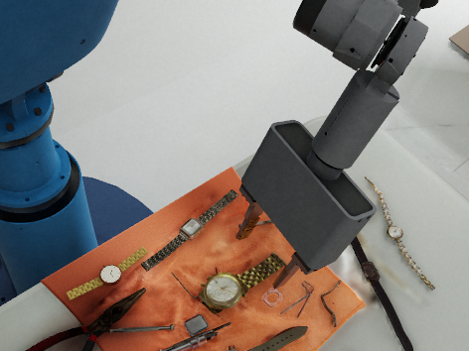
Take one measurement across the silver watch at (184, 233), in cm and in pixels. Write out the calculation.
True span ≈ 16.5 cm
Endpoints: (143, 267), (236, 193)
Apparent span = √((236 - 143)² + (267 - 193)²) = 119 px
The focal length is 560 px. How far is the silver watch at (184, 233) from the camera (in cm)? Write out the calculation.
Distance from the camera = focal length × true span / apparent span = 560 × 16.5 / 119 = 77.6 cm
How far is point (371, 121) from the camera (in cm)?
49.7
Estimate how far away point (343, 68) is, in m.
2.114
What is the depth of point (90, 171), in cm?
166.3
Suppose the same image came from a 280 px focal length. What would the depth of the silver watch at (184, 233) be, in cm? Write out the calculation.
Distance from the camera = focal length × true span / apparent span = 280 × 16.5 / 119 = 38.8 cm
